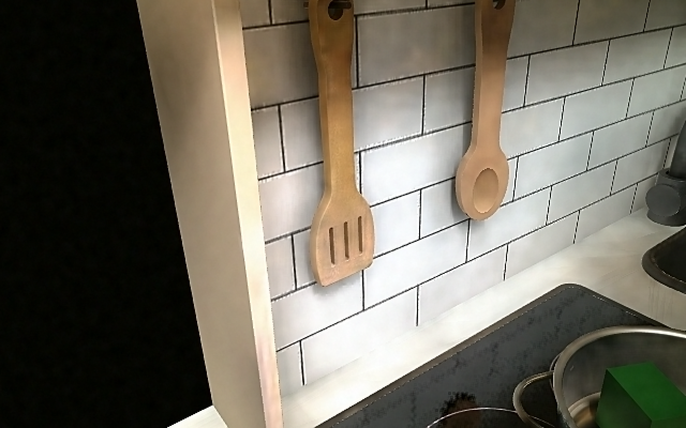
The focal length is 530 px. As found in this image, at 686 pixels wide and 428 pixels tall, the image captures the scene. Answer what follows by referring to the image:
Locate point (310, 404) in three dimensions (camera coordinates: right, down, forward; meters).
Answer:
(-0.020, 0.120, 0.332)

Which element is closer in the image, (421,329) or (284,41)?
(284,41)

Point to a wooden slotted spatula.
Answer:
(331,263)

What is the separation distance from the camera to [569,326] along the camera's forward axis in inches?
15.11

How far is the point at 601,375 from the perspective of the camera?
30.9cm

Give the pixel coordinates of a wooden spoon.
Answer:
(488, 190)

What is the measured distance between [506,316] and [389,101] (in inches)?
7.70

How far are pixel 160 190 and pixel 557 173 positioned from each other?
2.565 ft

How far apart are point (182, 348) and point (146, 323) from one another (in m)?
0.094

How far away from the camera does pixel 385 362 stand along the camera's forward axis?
1.193 feet

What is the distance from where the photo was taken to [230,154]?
0.610 ft

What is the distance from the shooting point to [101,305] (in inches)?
40.54

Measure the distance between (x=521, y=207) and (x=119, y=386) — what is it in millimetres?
1003

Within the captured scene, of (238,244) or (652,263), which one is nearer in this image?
(238,244)

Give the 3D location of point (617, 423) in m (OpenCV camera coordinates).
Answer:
(0.147, 0.112, 0.283)

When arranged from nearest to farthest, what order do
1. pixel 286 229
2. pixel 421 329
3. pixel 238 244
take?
pixel 238 244 → pixel 286 229 → pixel 421 329

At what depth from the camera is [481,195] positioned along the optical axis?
1.171ft

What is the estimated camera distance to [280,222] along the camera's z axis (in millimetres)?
291

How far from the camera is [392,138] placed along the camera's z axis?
319 mm
